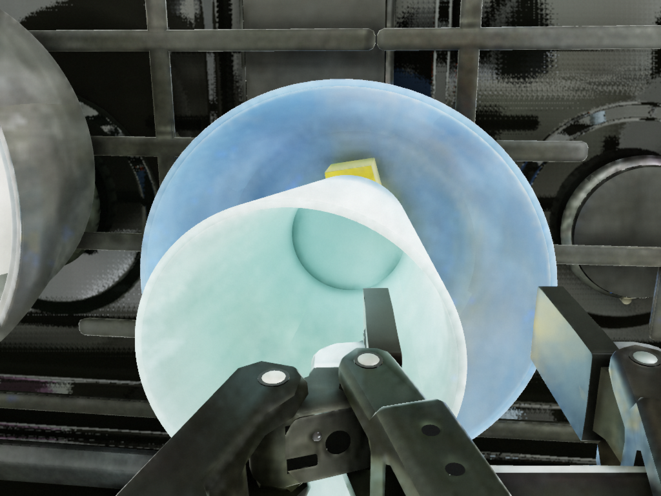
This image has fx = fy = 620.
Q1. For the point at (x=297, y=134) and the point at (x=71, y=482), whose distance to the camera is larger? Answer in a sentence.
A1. Of the pair the point at (x=297, y=134) and the point at (x=71, y=482), the one farther out is the point at (x=71, y=482).

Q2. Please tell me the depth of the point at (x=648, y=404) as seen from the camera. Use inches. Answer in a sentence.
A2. Measured from the camera, the point at (x=648, y=404) is 3.9 inches away.

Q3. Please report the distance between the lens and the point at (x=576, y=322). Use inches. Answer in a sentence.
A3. Measured from the camera, the point at (x=576, y=322) is 5.6 inches away.

